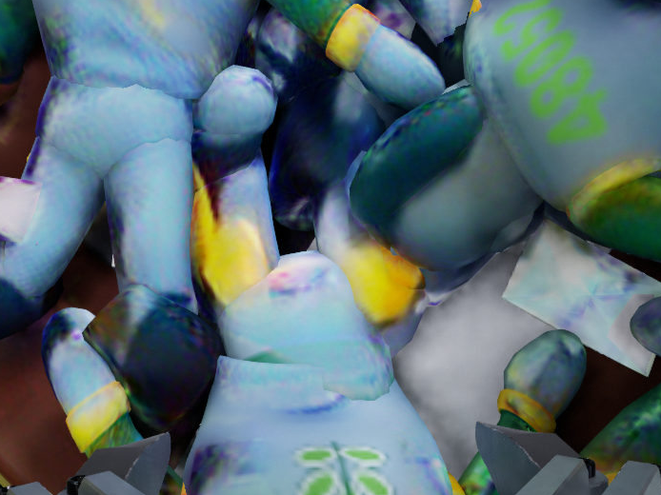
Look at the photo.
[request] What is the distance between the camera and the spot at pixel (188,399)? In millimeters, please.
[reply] 260 millimetres
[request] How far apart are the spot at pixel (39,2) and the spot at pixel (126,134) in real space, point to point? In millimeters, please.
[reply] 59 millimetres
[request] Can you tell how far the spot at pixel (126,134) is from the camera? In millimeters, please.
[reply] 266 millimetres
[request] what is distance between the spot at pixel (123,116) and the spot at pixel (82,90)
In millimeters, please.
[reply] 17 millimetres
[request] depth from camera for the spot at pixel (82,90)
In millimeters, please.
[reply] 262 millimetres
